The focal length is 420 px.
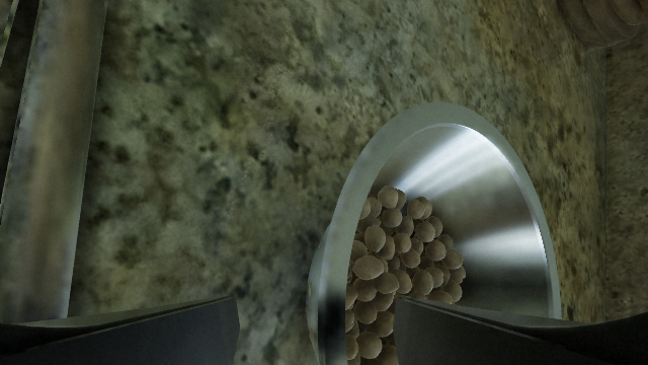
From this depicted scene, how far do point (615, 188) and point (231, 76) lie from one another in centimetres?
41.0

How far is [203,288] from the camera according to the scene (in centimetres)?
13.2

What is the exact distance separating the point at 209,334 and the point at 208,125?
0.077 metres

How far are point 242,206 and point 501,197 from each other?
4.47 inches

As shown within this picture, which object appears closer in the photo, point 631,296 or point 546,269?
point 546,269

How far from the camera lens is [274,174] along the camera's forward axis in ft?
0.509

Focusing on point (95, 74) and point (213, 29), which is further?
point (213, 29)

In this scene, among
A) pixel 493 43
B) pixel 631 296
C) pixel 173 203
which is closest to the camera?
pixel 173 203

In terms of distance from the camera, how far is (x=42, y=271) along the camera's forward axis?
0.310 ft

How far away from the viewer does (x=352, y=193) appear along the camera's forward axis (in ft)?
0.363

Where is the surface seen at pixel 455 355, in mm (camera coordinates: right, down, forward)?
(19, 25, 62)

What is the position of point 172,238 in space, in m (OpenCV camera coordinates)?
(-0.046, 0.017, 0.127)

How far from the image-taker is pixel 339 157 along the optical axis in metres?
0.178

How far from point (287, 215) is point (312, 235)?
0.014 m

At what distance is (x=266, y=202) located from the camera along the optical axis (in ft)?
0.497

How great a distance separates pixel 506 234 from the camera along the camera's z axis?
0.629 ft

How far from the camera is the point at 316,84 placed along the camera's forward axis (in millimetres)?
175
